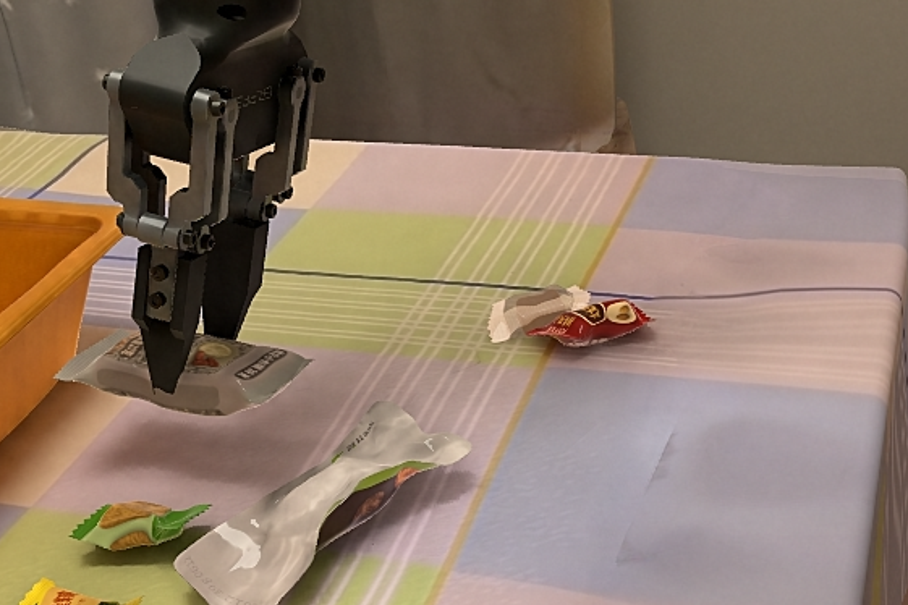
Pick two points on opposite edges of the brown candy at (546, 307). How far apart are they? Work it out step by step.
Actual size ≈ 4.5 cm
Endpoints: (488, 324), (590, 296)
Size in pixels = sqrt((590 - 488)^2 + (324 - 296)^2) = 106 px
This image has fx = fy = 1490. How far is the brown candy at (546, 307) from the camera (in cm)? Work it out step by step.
Depth = focal length * actual size / size in pixels = 1490 * 4.5 / 106 = 63.3 cm
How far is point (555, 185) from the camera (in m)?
0.771
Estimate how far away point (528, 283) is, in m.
0.676
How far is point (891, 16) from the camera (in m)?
1.838
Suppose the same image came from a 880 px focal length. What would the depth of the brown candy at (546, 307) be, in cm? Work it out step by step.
Depth = focal length * actual size / size in pixels = 880 * 4.5 / 106 = 37.4 cm
